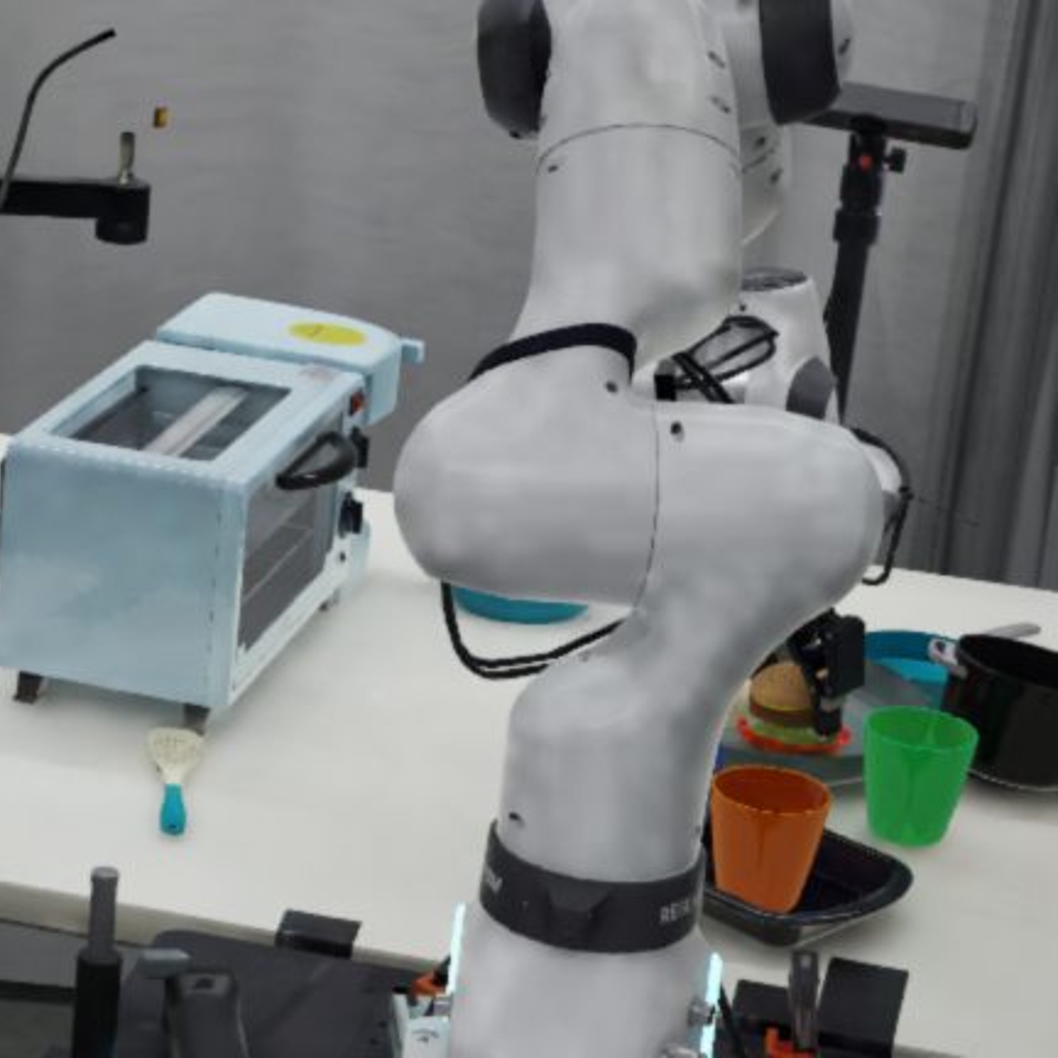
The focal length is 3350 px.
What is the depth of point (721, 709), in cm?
176.4
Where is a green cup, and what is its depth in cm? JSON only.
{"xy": [909, 750], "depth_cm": 229.8}
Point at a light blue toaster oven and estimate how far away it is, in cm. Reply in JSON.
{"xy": [157, 522], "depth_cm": 239.8}
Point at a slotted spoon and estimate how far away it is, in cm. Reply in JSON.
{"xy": [184, 750], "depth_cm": 240.2}
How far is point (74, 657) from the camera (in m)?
2.45
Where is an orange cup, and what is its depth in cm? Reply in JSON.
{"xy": [765, 816], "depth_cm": 217.1}
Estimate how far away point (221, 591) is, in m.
2.40
